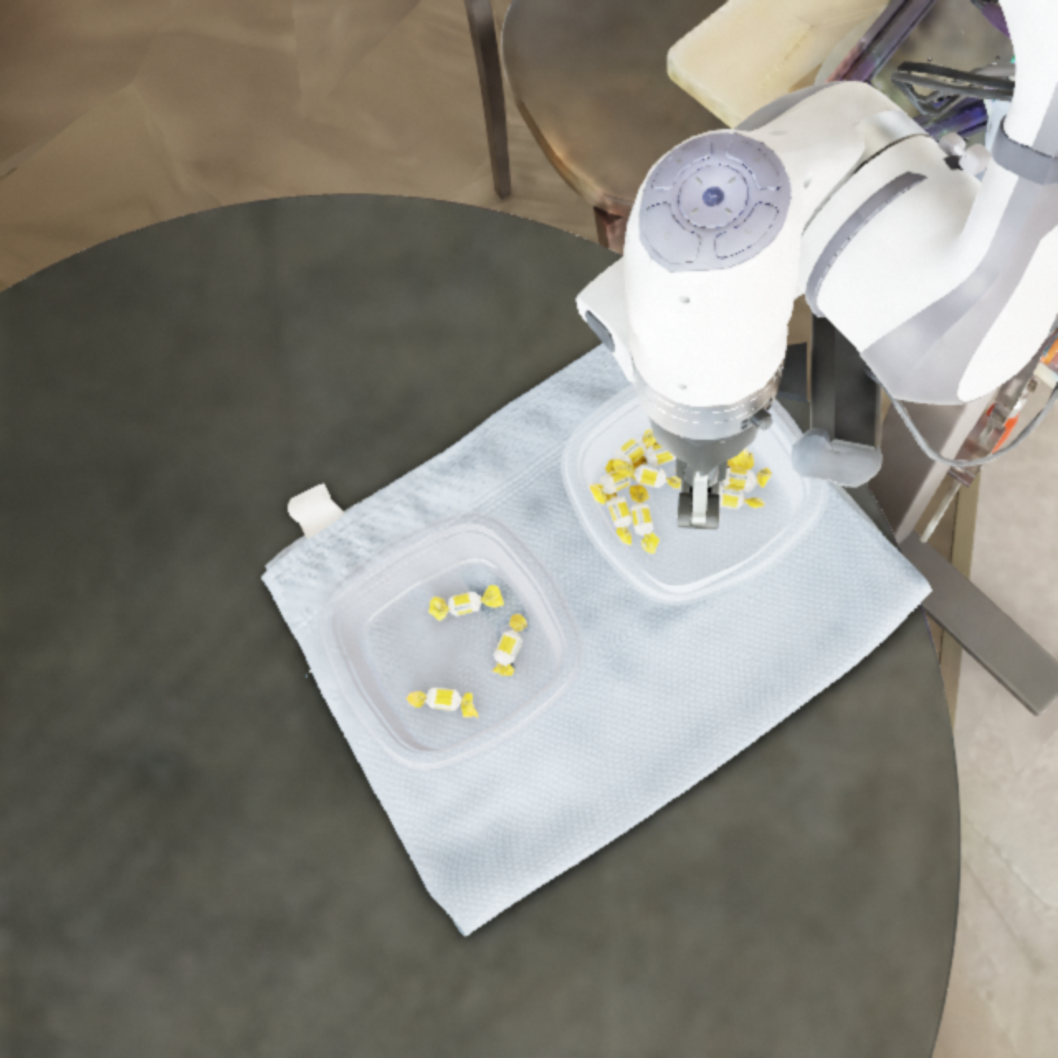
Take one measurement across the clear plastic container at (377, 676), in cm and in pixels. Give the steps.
Real size ≈ 17.9 cm
Opposite edges: (347, 708), (552, 572)
Size in pixels = √((552 - 347)² + (708 - 572)²) = 246 px
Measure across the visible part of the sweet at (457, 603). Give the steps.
Real size ≈ 5.7 cm
Opposite edges: (430, 609), (500, 595)
Size in pixels = √((500 - 430)² + (609 - 595)²) = 71 px
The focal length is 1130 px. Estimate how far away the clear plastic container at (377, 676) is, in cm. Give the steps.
Distance = focal length × real size / size in pixels = 1130 × 17.9 / 246 = 82.2 cm
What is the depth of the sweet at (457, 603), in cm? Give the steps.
Distance = focal length × real size / size in pixels = 1130 × 5.7 / 71 = 90.7 cm
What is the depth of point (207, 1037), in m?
0.817
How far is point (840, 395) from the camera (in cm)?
65.4
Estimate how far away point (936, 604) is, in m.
1.586
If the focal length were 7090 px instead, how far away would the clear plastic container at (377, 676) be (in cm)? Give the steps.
Distance = focal length × real size / size in pixels = 7090 × 17.9 / 246 = 515.9 cm
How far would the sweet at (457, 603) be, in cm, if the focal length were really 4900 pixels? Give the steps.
Distance = focal length × real size / size in pixels = 4900 × 5.7 / 71 = 393.4 cm
